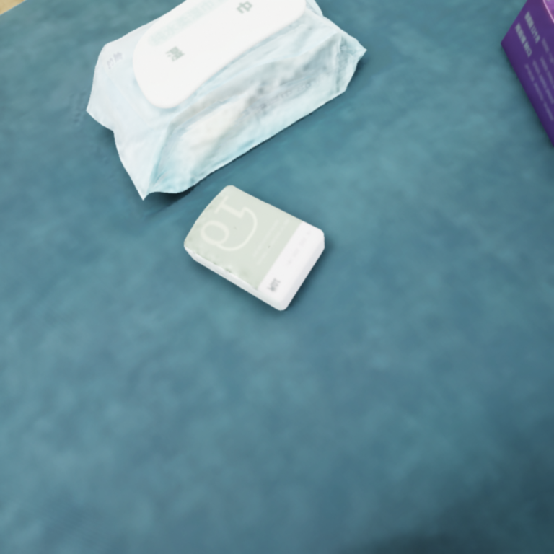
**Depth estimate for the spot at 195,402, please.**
about 23.1 cm

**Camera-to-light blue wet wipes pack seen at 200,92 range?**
about 24.5 cm

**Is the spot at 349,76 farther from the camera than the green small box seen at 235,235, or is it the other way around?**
the spot at 349,76

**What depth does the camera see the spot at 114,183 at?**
about 29.1 cm

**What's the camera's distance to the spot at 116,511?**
about 21.7 cm

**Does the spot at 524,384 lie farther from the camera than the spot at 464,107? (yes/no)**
no

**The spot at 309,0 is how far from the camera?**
about 29.8 cm

